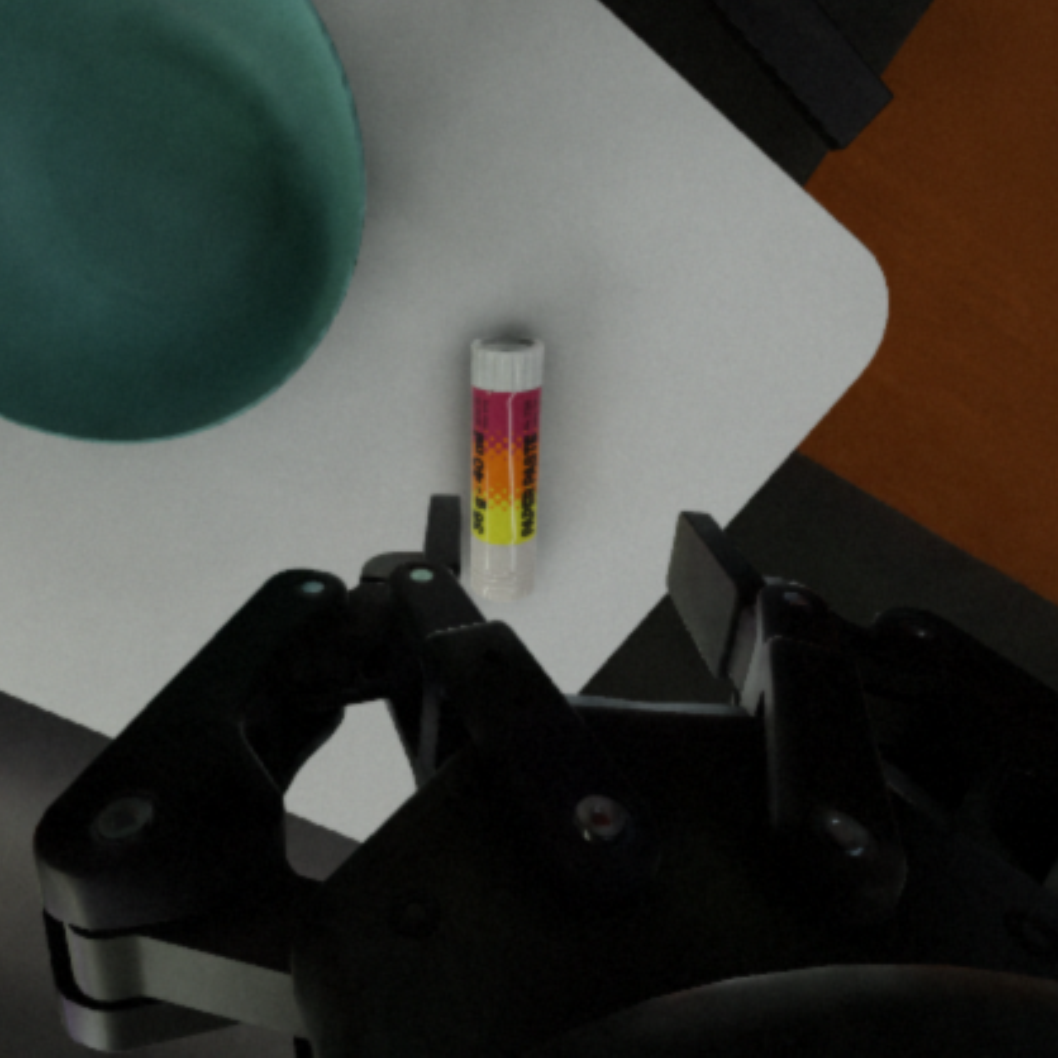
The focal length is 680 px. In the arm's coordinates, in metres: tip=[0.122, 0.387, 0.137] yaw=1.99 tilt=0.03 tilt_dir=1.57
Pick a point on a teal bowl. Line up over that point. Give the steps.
Teal bowl: pixel (170, 249)
Where the gripper would land: (518, 406)
Error right in the picture ≈ -0.143 m
Error up in the picture ≈ 0.048 m
Picture right, in the arm's axes = (cos(yaw), sin(yaw)) = (cos(1.99), sin(1.99)) = (-0.407, 0.913)
Picture up, in the arm's axes = (-sin(yaw), cos(yaw)) = (-0.913, -0.407)
Move = error right × picture right + error up × picture up = -0.143 × (-0.407, 0.913) + 0.048 × (-0.913, -0.407) = (0.014, -0.150) m
Target = tip + move = (0.122, 0.387) + (0.014, -0.150) = (0.136, 0.237) m
Distance to move = √(0.014² + (-0.150)²) = 0.151 m
Lined up already (within 0.02 m)? 0.151 ≥ 0.02, so no
